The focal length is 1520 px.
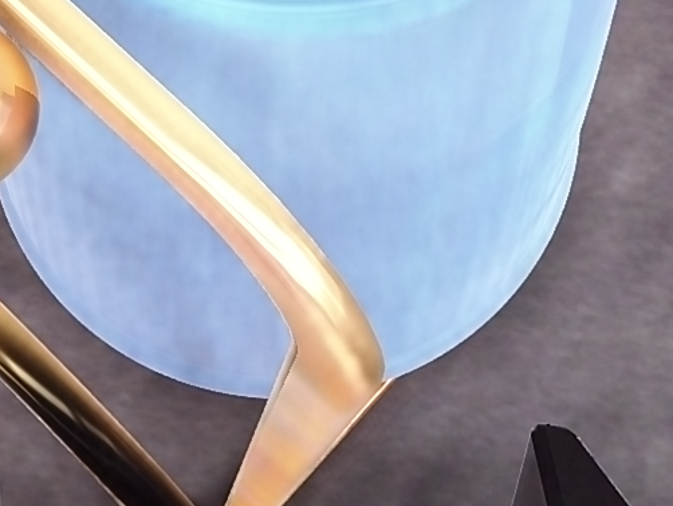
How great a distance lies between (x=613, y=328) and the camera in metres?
0.254

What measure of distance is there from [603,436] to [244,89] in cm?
14.9

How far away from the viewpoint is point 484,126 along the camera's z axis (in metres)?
0.135

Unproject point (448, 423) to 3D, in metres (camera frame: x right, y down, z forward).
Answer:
(0.018, 0.028, 0.249)

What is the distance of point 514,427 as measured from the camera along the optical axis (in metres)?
0.249

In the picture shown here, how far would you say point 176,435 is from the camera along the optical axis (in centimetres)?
24.5

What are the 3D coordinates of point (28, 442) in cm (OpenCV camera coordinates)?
(-5.0, 3.1, 24.3)

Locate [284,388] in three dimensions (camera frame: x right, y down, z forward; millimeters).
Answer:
(-3, 9, 101)

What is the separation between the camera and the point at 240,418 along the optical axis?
246mm

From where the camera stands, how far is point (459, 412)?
249 millimetres

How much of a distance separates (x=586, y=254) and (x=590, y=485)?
0.508ft

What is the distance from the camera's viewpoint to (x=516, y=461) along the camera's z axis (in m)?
0.248

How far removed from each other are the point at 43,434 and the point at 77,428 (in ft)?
0.574

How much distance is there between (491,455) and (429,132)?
0.418 feet

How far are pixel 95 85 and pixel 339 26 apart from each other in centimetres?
3.5

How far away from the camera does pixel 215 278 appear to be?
161mm

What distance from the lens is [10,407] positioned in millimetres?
244

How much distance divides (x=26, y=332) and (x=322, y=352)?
1.8 cm
